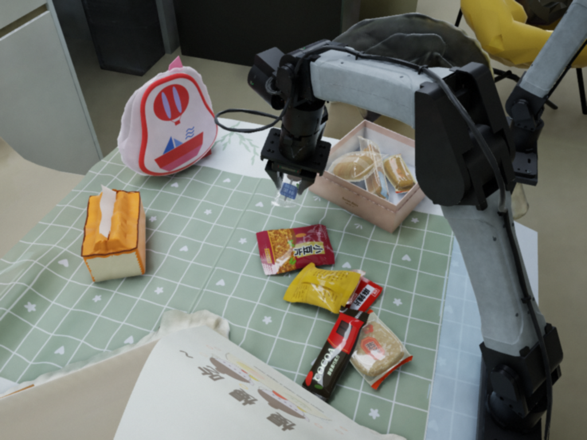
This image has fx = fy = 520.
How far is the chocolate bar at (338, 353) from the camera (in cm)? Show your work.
Physical span ≈ 4.3 cm
Endpoints: (323, 346), (349, 359)
Span in the image = √((349 - 323)² + (359 - 346)²) = 29 px
Distance = focal length · physical span / span in the image = 520 · 4.3 / 29 = 77.1 cm
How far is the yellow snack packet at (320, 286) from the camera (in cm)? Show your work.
Physical span ≈ 10.1 cm
Endpoints: (293, 279), (350, 294)
Span in the image = √((350 - 293)² + (294 - 279)²) = 59 px
Distance = focal length · physical span / span in the image = 520 · 10.1 / 59 = 89.0 cm
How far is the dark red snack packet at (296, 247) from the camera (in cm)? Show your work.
Physical span ≈ 12.9 cm
Endpoints: (259, 254), (330, 242)
Span in the image = √((330 - 259)² + (254 - 242)²) = 72 px
Distance = focal length · physical span / span in the image = 520 · 12.9 / 72 = 93.2 cm
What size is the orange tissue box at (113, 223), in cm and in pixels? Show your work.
Physical span ≈ 16.2 cm
Endpoints: (113, 189), (113, 279)
Span in the image = 279 - 189 = 90 px
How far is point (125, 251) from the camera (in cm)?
83.5
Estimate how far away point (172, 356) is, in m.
0.57
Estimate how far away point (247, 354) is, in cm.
74.4
